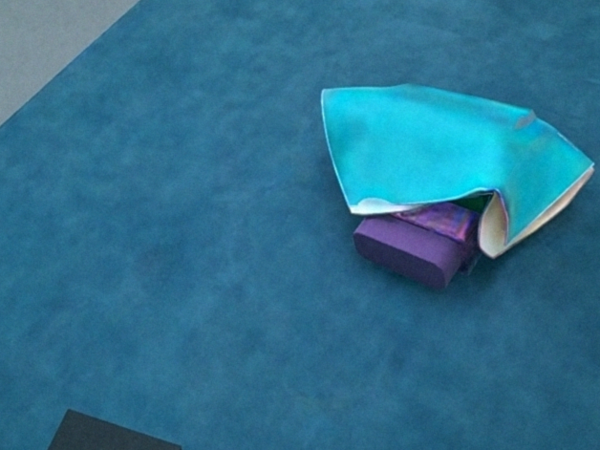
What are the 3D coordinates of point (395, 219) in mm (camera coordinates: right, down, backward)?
(50, -3, -422)

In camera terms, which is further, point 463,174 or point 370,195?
point 370,195

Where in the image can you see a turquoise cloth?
(375, 131)

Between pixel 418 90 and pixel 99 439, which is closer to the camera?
pixel 99 439

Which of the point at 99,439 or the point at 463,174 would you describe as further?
the point at 463,174

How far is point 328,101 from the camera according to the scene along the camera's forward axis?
1.475 ft

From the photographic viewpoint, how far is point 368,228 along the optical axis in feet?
1.383

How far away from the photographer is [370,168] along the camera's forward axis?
1.393 ft

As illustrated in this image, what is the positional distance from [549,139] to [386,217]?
0.090 m

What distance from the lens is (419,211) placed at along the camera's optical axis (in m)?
0.417

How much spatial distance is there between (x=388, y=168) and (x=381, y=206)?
0.020 metres

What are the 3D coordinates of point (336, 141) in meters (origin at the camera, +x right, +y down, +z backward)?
(0.020, -0.045, -0.441)

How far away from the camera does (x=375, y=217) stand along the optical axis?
0.426 m

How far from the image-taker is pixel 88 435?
163 millimetres

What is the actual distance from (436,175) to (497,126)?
3.8cm

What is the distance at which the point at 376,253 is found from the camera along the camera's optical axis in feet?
1.400

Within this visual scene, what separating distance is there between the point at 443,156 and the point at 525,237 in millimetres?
63

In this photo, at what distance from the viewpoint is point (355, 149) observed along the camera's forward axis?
431 mm
